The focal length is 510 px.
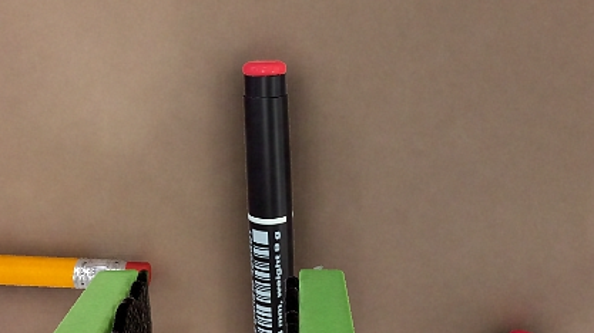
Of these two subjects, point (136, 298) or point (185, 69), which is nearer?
point (136, 298)

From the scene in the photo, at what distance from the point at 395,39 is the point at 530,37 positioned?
0.03m

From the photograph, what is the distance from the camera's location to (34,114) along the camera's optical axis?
0.12 m

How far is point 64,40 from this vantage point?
0.11m

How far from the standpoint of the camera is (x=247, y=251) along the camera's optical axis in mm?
126

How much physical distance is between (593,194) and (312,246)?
69 millimetres

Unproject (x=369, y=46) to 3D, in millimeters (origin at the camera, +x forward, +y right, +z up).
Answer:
(113, 16, 27)

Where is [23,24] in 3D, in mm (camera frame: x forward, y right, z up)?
(110, -60, 31)

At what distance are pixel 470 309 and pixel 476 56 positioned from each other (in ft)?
0.21

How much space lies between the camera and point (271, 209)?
0.366 feet

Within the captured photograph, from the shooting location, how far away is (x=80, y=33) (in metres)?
0.11

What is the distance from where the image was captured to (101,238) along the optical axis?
12.5 centimetres

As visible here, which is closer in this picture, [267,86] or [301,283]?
[301,283]

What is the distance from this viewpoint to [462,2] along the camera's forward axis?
0.11 meters

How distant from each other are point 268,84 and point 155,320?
0.230ft

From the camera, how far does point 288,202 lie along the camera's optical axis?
0.11 meters

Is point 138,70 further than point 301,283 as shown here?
Yes
